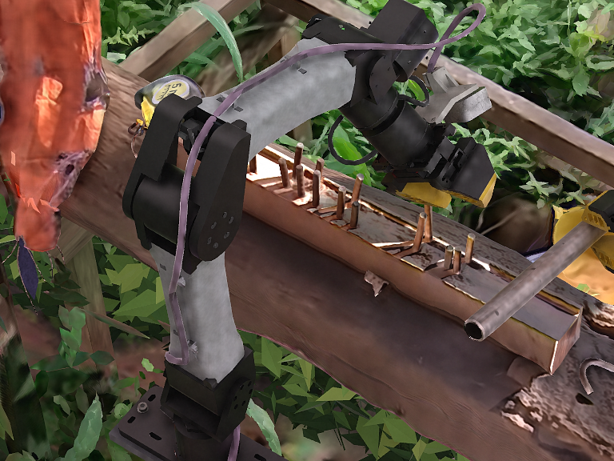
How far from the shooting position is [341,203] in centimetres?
203.8

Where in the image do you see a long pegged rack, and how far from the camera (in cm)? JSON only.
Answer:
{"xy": [270, 190], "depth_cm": 208.7}

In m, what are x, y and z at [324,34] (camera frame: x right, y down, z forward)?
(0.017, -0.189, 1.721)

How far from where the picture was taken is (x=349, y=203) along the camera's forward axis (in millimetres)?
2072

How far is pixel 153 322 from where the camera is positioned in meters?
2.928

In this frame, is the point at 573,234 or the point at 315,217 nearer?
the point at 573,234

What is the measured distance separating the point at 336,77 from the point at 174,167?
0.184 meters

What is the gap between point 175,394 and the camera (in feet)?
6.062

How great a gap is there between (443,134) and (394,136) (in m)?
0.050

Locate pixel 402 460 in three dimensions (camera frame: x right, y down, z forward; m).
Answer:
(0.151, 0.364, 2.816)

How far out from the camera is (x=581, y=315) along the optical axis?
1965 mm

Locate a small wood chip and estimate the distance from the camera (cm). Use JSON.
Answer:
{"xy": [378, 280], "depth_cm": 203.8}

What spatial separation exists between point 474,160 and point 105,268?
1293 millimetres

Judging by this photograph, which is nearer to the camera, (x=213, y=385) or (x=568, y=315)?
(x=213, y=385)

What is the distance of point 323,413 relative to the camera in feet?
9.222

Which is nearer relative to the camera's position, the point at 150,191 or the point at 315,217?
the point at 150,191

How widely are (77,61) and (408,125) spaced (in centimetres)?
58.2

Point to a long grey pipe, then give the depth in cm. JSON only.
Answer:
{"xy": [496, 318], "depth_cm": 182.2}

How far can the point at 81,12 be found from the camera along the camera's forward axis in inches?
86.69

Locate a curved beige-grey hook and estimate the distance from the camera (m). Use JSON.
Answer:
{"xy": [588, 386], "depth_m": 1.940}

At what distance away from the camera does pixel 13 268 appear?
9.768 feet
